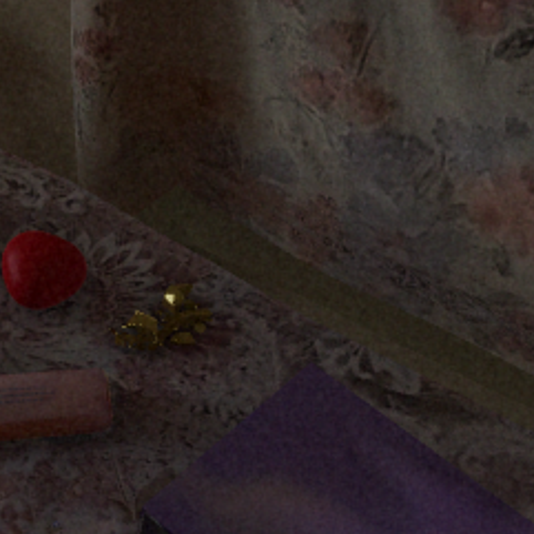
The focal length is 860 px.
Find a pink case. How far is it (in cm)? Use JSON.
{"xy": [72, 404], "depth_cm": 65.4}
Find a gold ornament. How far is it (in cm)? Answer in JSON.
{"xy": [180, 291], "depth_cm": 75.4}
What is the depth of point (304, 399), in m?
0.43
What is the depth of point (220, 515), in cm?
38.5
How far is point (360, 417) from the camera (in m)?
0.43
